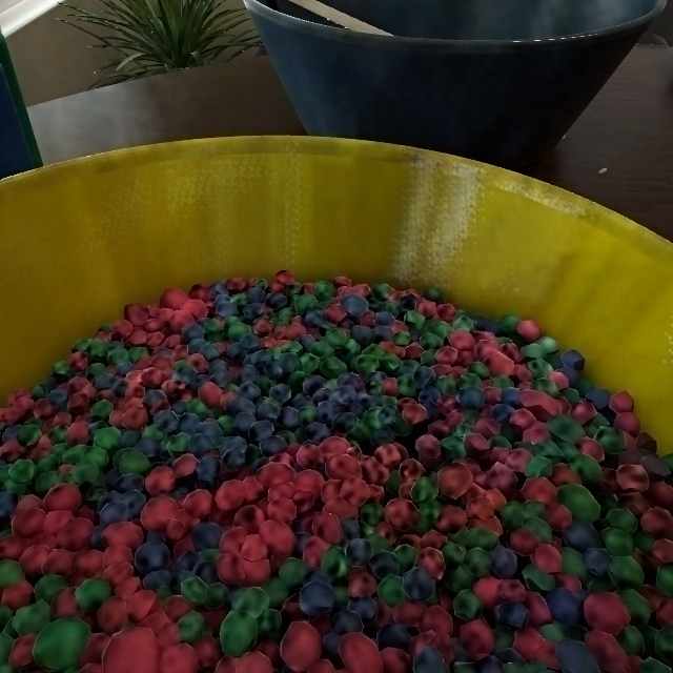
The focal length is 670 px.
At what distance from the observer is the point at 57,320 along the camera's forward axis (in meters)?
0.153

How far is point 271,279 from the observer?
16.9 centimetres

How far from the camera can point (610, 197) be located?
0.272 m

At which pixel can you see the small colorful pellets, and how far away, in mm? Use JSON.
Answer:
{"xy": [415, 561], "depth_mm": 109}

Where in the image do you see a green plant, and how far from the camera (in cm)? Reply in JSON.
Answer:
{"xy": [177, 51], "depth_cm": 125.4}

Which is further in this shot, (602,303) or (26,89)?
(26,89)

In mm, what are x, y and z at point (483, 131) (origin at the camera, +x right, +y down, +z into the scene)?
(55, -77, 250)

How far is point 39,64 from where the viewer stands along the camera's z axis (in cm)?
116.1

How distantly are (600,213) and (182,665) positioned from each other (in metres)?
0.111

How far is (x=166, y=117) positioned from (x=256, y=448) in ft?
0.812

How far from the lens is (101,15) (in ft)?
4.503

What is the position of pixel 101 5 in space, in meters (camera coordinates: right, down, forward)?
(-0.482, -0.678, 1.369)

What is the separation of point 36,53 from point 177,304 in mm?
1197

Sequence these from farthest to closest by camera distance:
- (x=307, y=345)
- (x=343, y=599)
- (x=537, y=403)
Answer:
(x=307, y=345) → (x=537, y=403) → (x=343, y=599)

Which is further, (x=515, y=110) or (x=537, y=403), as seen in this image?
(x=515, y=110)

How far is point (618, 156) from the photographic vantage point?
0.300m

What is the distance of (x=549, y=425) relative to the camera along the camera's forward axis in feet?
0.410

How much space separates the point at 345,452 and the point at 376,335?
0.110 feet

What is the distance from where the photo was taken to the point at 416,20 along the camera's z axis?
356mm
